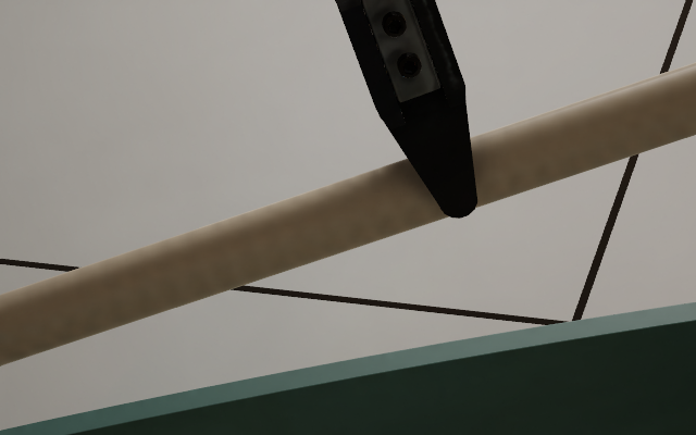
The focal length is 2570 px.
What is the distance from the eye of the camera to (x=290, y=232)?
584 millimetres

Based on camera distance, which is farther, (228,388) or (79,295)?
(228,388)

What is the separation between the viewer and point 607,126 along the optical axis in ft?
1.906

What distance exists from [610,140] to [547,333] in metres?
0.087

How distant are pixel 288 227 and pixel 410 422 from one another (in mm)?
95

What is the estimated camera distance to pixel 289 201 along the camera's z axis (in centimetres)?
58.8

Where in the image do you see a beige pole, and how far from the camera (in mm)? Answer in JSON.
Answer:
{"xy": [349, 203], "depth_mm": 584}

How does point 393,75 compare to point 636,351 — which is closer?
point 393,75

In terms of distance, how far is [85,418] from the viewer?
653mm

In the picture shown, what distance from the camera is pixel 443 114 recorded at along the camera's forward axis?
1.867 feet

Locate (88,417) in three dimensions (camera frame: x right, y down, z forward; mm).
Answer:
(-66, 51, 653)

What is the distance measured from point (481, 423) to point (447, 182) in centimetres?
10.3

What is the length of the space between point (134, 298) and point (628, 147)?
0.118m

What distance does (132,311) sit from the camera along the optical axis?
1.929 feet

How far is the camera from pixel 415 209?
584mm

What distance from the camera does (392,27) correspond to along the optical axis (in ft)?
1.817

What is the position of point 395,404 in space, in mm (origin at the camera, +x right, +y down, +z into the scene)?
(12, 48, 656)

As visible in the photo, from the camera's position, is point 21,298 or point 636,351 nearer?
point 21,298
